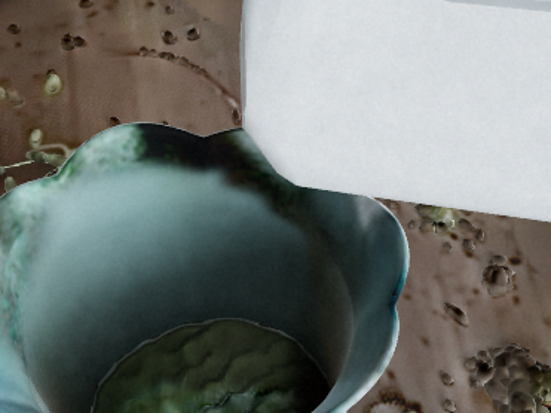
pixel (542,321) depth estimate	43.5 centimetres
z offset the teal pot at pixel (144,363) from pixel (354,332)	7.5 centimetres
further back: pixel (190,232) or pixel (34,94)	pixel (34,94)
